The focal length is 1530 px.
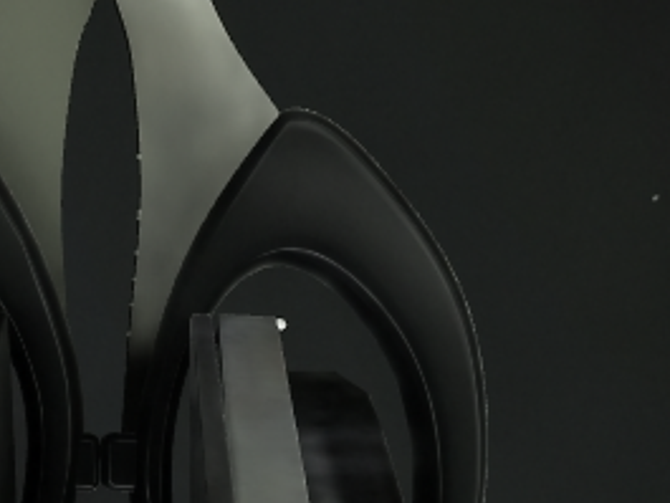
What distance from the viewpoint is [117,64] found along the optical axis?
24.5 centimetres

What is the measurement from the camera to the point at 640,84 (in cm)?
26.6

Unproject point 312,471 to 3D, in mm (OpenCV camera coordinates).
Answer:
(-2, 15, 106)

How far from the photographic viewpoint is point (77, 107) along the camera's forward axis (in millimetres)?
246

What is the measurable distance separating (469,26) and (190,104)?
13.5cm

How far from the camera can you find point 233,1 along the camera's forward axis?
0.247 metres

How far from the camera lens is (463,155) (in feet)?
0.859

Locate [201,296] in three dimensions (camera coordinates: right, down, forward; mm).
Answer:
(-11, 4, 125)

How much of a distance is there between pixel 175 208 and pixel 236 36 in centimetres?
12.5

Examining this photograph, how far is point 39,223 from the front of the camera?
0.127 m

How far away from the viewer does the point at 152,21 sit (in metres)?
0.129

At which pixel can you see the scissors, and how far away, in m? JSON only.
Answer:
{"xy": [340, 226], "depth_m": 0.128}

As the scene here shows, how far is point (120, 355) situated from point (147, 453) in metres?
0.135

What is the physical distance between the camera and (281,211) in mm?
128
